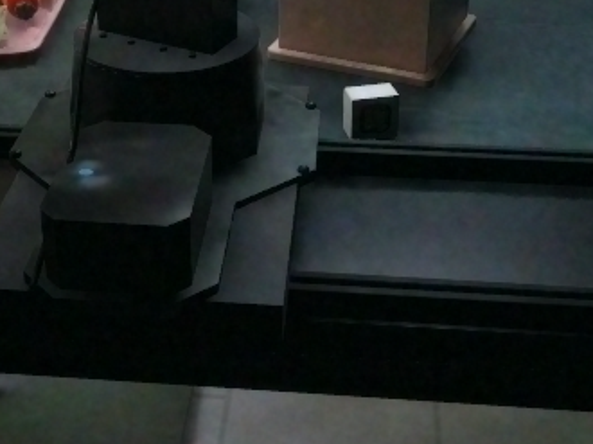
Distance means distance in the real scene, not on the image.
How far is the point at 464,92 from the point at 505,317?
0.304 metres

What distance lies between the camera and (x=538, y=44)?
1025mm

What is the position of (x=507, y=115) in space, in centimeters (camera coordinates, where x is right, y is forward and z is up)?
(16.7, 90.8, 8.5)

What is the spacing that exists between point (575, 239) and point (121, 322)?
0.311 m

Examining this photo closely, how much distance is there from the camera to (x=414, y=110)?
914mm

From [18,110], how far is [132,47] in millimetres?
217

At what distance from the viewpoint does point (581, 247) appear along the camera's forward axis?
759 millimetres

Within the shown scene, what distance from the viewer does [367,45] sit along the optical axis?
3.123ft

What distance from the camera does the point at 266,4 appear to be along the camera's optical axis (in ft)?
3.594

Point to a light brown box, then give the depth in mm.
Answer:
(405, 17), 926 mm

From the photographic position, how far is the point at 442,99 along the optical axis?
36.62 inches

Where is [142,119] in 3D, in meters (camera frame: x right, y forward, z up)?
(-0.096, 0.707, 0.064)

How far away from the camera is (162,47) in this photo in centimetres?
71.8

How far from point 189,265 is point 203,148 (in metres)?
0.082

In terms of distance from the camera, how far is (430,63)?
955mm
